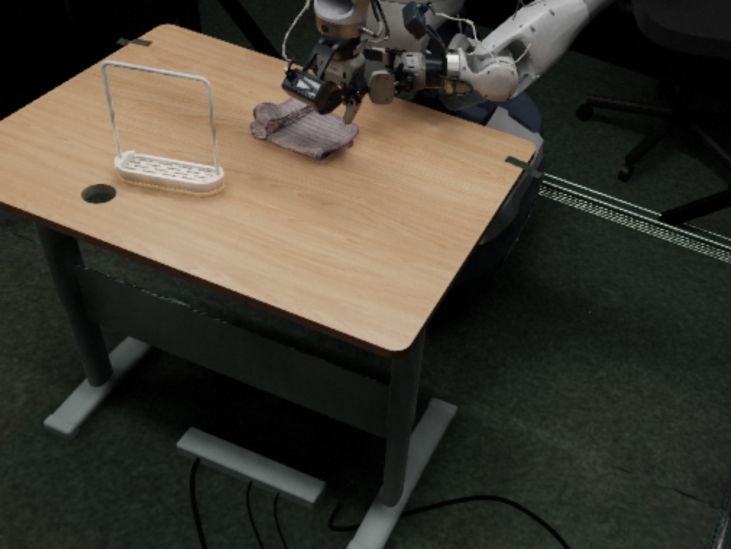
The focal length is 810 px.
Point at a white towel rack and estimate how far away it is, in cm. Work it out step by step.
Pixel: (146, 170)
Endpoints: (155, 68), (172, 192)
Span in pixels = √((172 - 155)² + (192 - 68)²) = 125 px
True span ≈ 18.7 cm
Depth = focal length × true span / span in pixels = 810 × 18.7 / 125 = 121.2 cm
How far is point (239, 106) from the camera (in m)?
1.431
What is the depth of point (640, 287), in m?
2.222
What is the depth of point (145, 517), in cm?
156.6
